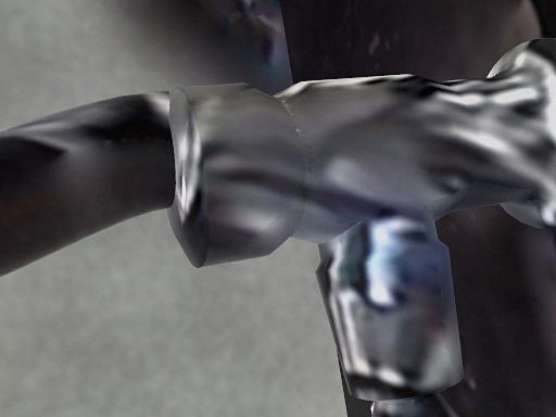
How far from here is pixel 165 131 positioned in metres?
0.099

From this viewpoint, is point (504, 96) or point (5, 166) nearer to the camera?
point (5, 166)

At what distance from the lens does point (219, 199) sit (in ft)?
0.300

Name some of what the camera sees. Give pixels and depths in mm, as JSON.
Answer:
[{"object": "chrome sink tap", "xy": [487, 148], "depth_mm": 111}]

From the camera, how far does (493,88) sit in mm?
117

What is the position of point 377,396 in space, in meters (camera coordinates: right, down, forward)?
(0.017, 0.032, 0.105)

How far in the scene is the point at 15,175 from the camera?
86 millimetres

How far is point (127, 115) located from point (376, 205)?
0.043 meters

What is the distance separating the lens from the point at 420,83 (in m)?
0.111

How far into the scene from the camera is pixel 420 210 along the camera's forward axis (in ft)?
0.353

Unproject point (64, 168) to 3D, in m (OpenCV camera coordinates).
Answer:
(-0.031, -0.006, 0.090)

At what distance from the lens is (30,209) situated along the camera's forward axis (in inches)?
3.40

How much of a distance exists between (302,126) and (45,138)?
0.129 ft

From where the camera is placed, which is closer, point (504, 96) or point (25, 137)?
point (25, 137)

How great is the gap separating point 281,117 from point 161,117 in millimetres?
20

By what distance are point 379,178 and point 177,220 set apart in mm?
35

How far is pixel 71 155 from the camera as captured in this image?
0.091 metres
